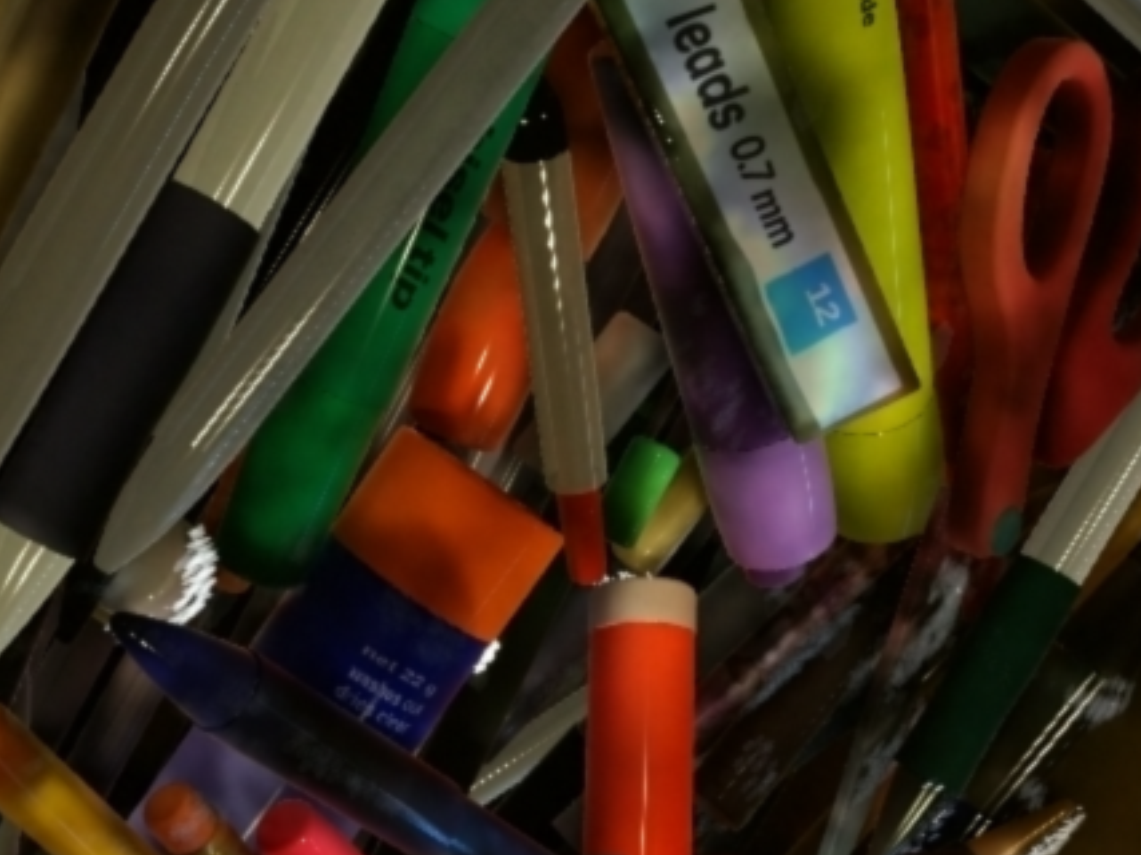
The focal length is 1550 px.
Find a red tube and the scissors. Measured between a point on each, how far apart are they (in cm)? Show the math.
Red tube: at (623, 818), depth ≈ 21.6 cm
Scissors: at (1048, 402), depth ≈ 21.9 cm
Offset in the image plane ≈ 8.4 cm
Depth offset = 21.9 - 21.6 = 0.3 cm
Distance = √(offset in the image plane² + depth offset²) = √(8.4² + 0.3²) = 8.4 cm
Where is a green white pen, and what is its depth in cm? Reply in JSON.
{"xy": [995, 682], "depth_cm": 23.2}
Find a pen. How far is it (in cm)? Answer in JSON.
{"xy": [573, 450], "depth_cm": 20.7}
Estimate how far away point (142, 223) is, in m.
0.156
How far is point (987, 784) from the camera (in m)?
0.247
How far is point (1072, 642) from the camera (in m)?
0.243
